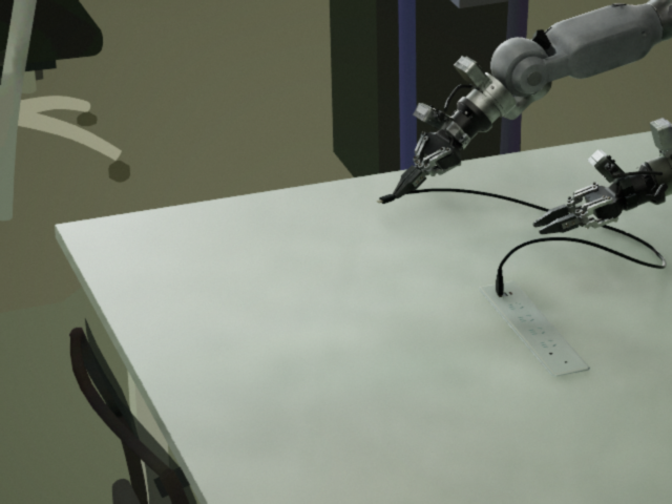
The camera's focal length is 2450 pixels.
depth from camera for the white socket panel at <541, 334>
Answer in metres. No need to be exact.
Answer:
3.7
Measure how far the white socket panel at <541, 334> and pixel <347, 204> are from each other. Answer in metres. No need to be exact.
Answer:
0.5
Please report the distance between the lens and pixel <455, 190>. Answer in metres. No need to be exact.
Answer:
4.0
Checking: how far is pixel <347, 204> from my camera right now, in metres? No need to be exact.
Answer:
4.1
